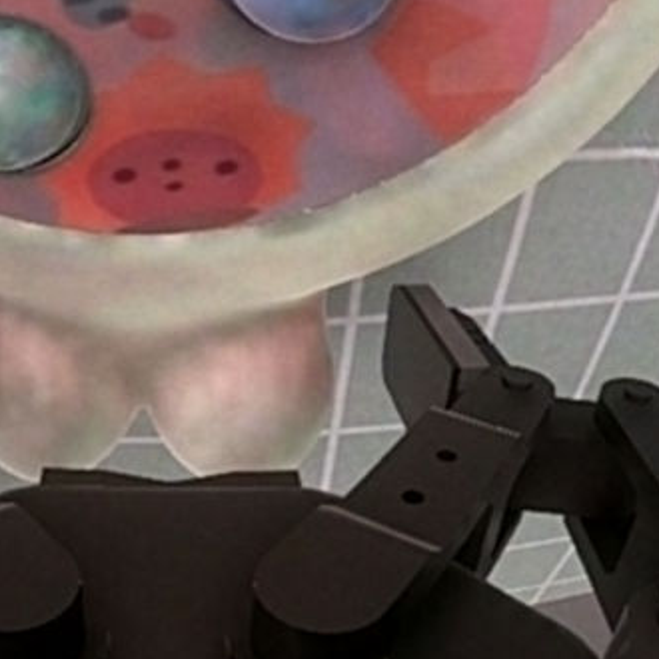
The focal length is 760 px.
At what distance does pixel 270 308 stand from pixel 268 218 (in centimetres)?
2.9

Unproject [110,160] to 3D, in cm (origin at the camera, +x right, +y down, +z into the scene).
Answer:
(-2.9, -2.2, 9.6)

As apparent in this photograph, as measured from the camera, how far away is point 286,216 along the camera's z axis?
0.350 feet

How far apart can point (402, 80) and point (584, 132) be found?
3.4cm

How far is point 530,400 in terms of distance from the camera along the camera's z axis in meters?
0.108

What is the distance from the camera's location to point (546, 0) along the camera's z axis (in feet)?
0.290

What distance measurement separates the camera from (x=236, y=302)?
12.4cm

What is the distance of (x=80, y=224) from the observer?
0.337 feet

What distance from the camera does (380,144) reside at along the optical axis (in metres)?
0.100

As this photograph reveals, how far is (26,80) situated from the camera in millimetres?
81

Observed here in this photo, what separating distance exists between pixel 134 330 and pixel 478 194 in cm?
6.1

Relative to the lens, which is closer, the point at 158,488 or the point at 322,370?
the point at 158,488

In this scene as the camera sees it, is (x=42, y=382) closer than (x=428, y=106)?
No

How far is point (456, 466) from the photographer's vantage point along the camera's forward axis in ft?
0.277

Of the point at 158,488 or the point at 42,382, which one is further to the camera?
the point at 42,382

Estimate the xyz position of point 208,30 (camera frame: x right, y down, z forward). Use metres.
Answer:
(-0.014, -0.035, 0.085)

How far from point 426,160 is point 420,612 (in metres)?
0.060

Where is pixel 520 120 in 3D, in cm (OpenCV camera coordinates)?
(2.7, -2.8, 10.0)

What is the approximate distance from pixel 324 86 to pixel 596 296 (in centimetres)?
13.5

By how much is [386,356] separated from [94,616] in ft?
0.321

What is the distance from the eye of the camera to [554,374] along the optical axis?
0.740 feet
